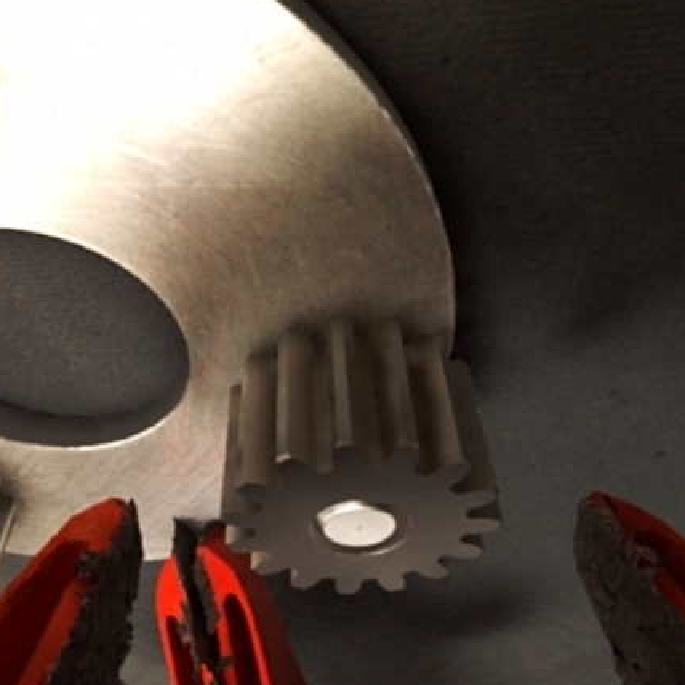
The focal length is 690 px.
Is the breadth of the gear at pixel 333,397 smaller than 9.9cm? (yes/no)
yes

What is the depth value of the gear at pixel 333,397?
I'd say 9.6cm.

